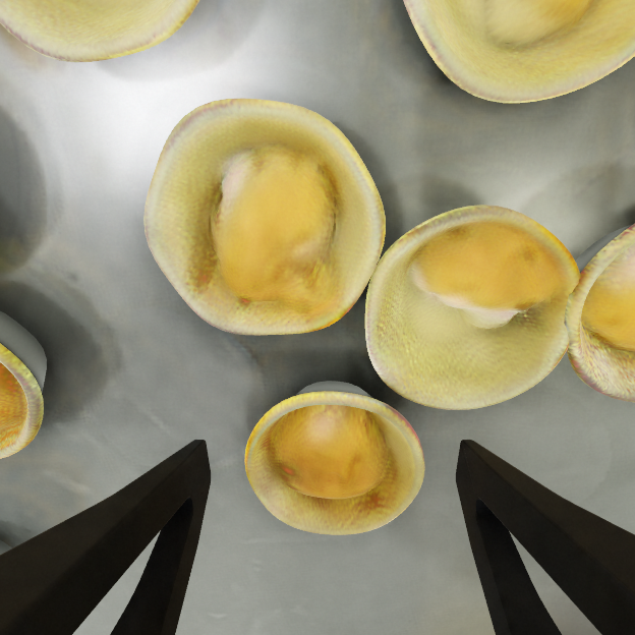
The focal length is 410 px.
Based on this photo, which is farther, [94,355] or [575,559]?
[94,355]

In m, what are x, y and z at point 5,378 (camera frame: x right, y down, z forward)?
(-0.084, 0.016, 0.110)

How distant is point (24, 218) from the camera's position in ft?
0.367

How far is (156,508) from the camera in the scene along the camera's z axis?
7.9 centimetres

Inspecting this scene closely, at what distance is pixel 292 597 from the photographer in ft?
0.565

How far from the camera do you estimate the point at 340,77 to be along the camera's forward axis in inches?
3.84

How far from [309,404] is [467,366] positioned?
0.151 ft

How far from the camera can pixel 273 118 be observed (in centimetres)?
8.2

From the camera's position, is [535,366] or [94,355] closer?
[535,366]

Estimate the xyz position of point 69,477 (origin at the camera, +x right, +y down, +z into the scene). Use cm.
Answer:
(-9.0, 5.8, 14.8)

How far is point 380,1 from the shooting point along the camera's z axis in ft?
0.301

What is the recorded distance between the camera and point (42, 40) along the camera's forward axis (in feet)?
0.261

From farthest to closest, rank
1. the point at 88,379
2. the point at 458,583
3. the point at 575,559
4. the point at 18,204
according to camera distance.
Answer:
the point at 458,583 → the point at 88,379 → the point at 18,204 → the point at 575,559

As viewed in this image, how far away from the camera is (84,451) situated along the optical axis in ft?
0.470

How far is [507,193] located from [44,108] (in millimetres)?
119

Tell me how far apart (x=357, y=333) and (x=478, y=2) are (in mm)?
84

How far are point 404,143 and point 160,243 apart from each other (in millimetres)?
65

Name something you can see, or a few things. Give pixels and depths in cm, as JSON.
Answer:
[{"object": "orange filled dough shell", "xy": [293, 455], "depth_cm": 11.9}]
